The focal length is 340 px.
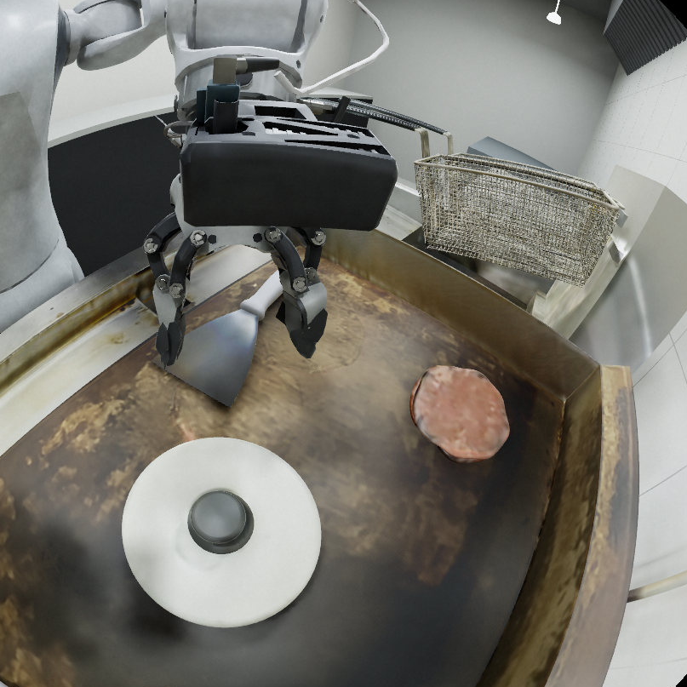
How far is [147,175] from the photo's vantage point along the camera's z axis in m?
1.427

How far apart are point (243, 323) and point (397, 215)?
2.126ft

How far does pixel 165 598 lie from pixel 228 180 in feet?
0.787

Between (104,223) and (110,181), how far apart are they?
0.725 feet

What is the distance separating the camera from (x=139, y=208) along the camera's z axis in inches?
58.96

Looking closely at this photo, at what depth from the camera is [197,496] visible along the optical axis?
0.212 metres

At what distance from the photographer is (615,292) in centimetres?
38.1

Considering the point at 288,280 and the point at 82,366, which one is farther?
the point at 82,366

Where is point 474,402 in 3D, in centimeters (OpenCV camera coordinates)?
(15.6, 6.8, 37.9)

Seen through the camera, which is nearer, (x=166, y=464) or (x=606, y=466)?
(x=166, y=464)

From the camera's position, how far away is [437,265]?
452 millimetres

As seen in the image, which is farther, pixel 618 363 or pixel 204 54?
pixel 618 363

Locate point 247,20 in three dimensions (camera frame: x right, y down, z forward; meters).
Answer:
(-0.052, -0.197, 0.134)

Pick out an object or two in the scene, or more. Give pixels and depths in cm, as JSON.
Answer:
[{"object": "larger pink raw burger patty", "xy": [479, 425], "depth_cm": 35.7}, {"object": "wire fryer basket", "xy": [357, 111], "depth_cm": 52.7}, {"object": "lidded pot", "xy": [226, 504], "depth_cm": 19.6}]

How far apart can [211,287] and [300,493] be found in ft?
1.168

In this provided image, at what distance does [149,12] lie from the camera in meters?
0.252

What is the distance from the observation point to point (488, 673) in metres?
0.181

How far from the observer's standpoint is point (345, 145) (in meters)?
0.096
